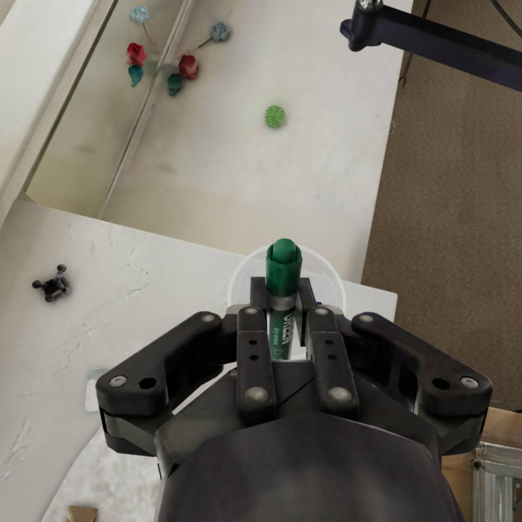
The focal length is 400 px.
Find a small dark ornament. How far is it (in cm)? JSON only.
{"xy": [51, 288], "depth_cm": 41.4}
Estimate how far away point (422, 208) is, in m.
1.646
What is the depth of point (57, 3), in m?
0.451
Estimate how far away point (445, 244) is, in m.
1.599
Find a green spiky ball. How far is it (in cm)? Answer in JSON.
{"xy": [277, 116], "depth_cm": 71.0}
